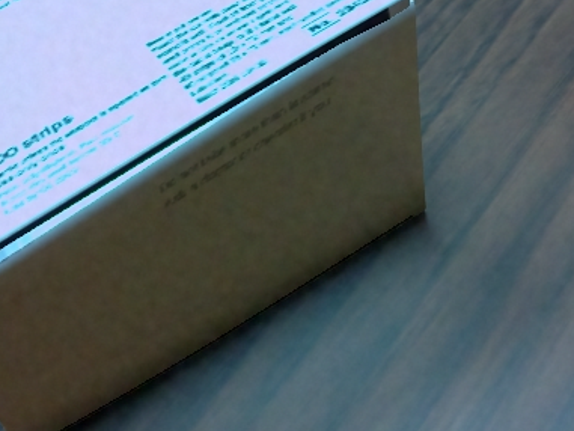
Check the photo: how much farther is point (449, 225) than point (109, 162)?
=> 31 millimeters
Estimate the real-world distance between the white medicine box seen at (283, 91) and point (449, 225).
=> 42 millimeters
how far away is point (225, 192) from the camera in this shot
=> 132 millimeters
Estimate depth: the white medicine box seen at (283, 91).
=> 128 millimeters
